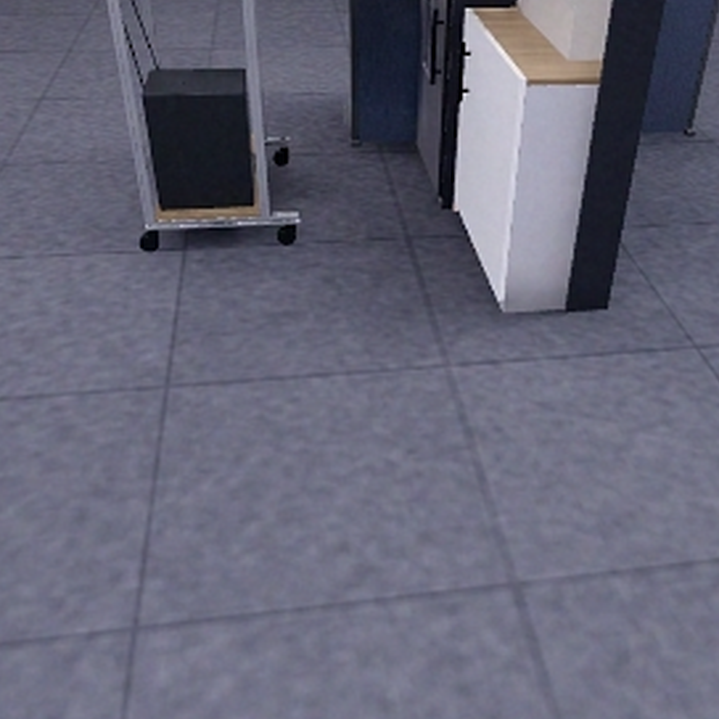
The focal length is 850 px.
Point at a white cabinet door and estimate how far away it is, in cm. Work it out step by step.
Location: (479, 56)
Edges: (486, 277), (492, 37)
Size in pixels = sqrt((492 - 486)^2 + (277 - 37)^2) = 240 px
Actual size: about 47.8 cm
Depth = focal length * actual size / size in pixels = 850 * 47.8 / 240 = 169.3 cm
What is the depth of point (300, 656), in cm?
106.5
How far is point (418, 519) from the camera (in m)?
1.260
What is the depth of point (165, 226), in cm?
185.1
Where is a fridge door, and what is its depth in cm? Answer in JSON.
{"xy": [437, 38], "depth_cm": 195.6}
